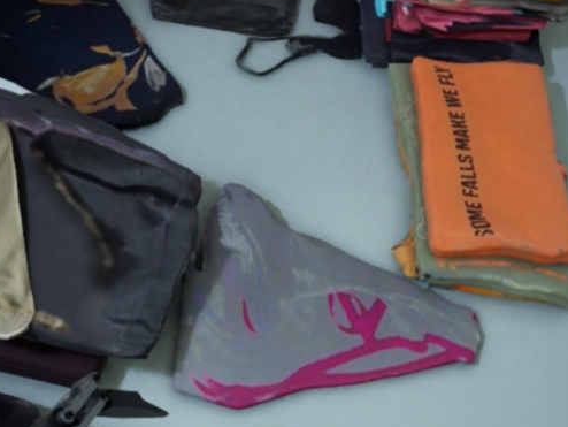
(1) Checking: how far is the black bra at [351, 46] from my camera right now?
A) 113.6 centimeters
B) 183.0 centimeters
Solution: A
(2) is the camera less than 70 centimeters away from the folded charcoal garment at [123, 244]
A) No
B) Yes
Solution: A
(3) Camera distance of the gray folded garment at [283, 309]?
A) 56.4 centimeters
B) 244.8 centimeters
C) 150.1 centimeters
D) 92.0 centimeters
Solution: D
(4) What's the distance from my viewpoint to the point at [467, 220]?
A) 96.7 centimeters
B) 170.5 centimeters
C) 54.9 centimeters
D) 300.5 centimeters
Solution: A
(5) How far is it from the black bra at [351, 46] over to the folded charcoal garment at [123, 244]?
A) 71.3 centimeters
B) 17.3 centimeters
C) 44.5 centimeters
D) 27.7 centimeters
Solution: C
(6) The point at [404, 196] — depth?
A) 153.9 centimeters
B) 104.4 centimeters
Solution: B
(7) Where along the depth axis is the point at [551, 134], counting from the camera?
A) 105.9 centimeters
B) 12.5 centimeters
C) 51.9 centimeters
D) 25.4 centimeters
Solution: A
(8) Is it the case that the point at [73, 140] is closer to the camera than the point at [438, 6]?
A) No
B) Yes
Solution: B
